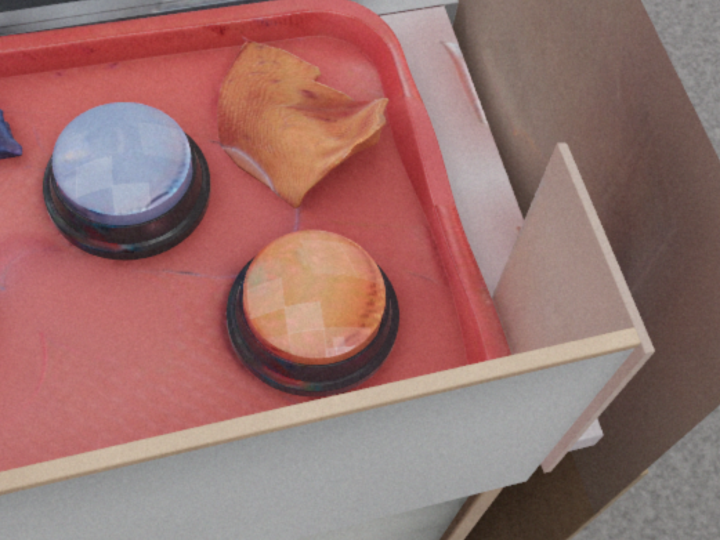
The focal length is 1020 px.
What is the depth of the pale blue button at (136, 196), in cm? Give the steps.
Real size ≈ 8.4 cm
Opposite edges: (66, 126), (181, 241)
Size in pixels = √((181 − 66)² + (241 − 126)²) = 163 px
Depth = focal length × real size ÷ size in pixels = 1020 × 8.4 ÷ 163 = 52.6 cm
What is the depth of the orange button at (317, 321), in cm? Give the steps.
Real size ≈ 8.3 cm
Opposite edges: (253, 257), (371, 375)
Size in pixels = √((371 − 253)² + (375 − 257)²) = 167 px
Depth = focal length × real size ÷ size in pixels = 1020 × 8.3 ÷ 167 = 50.7 cm
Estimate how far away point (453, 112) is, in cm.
60.4
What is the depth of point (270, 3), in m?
0.602
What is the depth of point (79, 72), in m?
0.587
